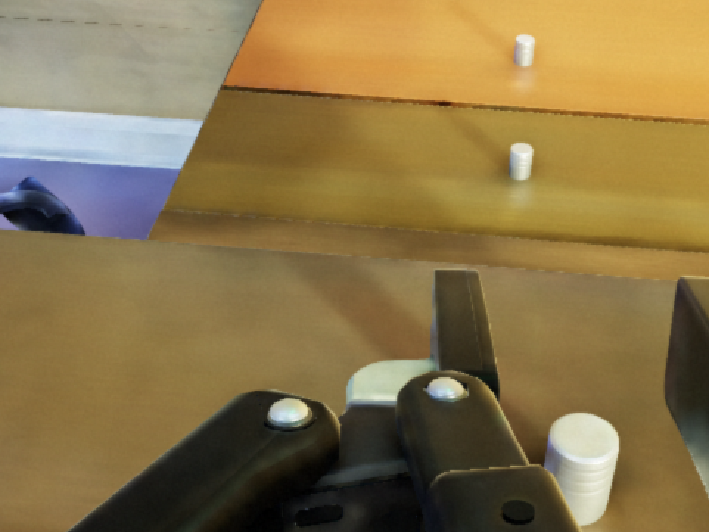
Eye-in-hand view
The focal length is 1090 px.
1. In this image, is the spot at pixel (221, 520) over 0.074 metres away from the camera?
yes
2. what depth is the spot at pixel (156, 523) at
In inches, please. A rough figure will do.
In this image, the depth of the spot at pixel (156, 523) is roughly 4 inches.
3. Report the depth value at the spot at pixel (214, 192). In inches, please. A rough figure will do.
In camera coordinates, the spot at pixel (214, 192) has a depth of 22 inches.
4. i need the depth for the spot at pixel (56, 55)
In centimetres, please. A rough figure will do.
The range from the camera to the spot at pixel (56, 55) is 135 centimetres.
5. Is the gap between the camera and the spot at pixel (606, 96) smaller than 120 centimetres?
yes
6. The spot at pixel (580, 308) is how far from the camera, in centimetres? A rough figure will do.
The distance between the lens and the spot at pixel (580, 308) is 22 centimetres.
